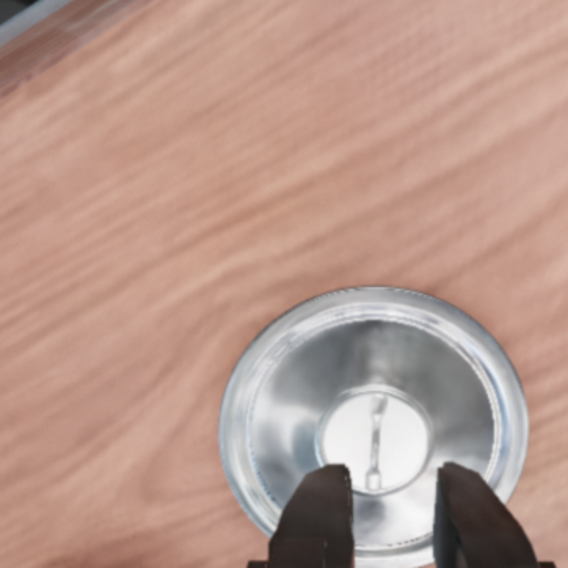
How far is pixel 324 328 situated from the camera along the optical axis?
0.225 m

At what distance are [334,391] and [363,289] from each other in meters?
0.033

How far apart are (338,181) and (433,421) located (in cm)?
8.0

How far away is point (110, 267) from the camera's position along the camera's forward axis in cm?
23.0

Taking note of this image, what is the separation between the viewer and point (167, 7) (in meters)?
0.213

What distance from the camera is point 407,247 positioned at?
8.63 inches

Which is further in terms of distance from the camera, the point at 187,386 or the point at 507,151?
the point at 187,386

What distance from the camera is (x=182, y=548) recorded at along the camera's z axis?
0.810 feet

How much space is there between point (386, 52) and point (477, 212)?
0.174 feet

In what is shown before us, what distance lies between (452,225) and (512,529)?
10.1 centimetres

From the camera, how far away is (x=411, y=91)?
21.1 centimetres

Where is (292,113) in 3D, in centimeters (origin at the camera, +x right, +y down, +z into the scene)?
(0.3, -4.9, 21.5)

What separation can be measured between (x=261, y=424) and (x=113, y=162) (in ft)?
0.301

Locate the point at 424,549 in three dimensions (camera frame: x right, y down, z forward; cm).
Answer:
(4.7, 9.0, 23.5)

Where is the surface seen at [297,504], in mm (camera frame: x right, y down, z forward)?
(3, 50, 160)

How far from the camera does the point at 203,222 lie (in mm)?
224

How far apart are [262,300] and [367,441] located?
0.183 ft

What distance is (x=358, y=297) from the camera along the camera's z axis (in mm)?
220

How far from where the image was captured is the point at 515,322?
0.220m

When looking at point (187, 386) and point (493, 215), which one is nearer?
point (493, 215)
